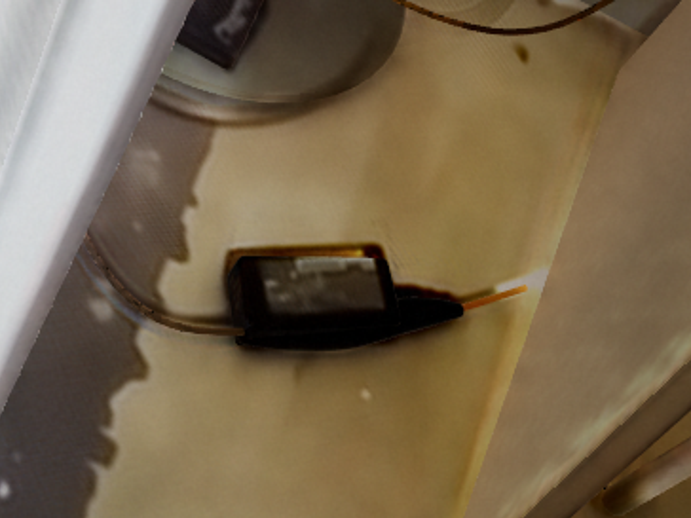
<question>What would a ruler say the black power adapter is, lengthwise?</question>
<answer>Around 0.159 metres.</answer>
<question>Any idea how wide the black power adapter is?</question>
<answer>Around 0.060 metres.</answer>
